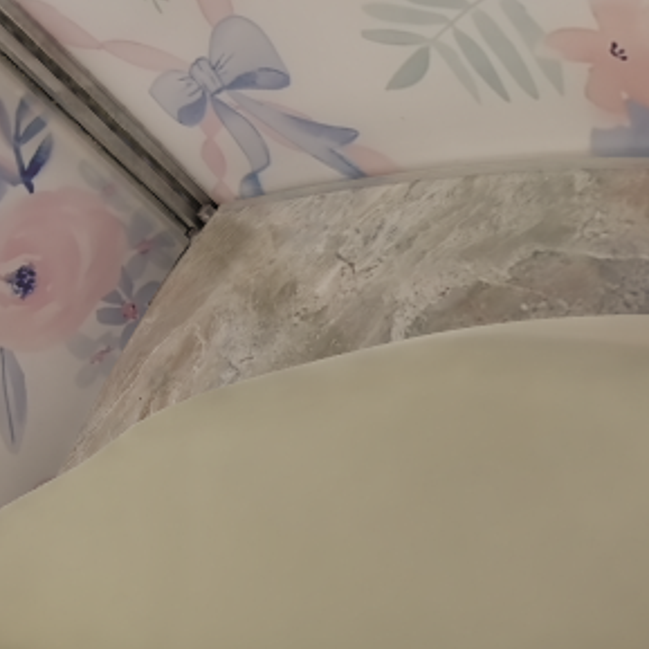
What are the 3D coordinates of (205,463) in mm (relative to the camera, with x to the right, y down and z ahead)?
(-17, 19, 85)

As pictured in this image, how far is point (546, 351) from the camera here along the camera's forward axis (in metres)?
0.07

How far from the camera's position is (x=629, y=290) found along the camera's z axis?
204mm

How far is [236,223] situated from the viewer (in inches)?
17.55

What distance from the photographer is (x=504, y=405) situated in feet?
0.21

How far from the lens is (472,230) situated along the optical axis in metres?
0.28

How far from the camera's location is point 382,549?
6.1 cm

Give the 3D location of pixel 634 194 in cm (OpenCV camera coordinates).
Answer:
(12.8, -6.2, 23.5)

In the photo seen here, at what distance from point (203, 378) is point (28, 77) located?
0.31m

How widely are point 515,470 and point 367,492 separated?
0.02m

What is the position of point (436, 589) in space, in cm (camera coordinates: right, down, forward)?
(1.1, 2.6, 5.4)

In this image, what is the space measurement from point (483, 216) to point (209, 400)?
21.5cm

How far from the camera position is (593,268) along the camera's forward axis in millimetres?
221

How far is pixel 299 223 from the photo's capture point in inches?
15.11

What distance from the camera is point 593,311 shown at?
0.21 m
